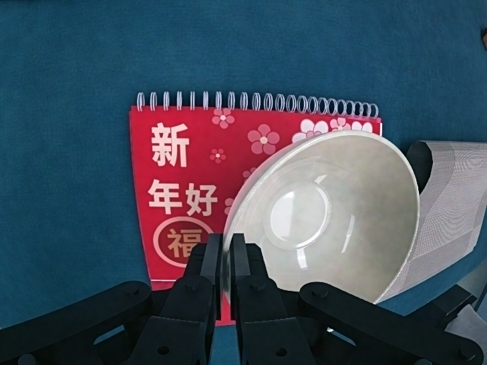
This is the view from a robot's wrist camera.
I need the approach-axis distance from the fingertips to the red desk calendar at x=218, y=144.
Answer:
About 2.9 in.
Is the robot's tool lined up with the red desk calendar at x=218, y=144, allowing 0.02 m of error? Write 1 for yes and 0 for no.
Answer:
0
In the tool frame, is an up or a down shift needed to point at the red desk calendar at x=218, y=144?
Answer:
Up.
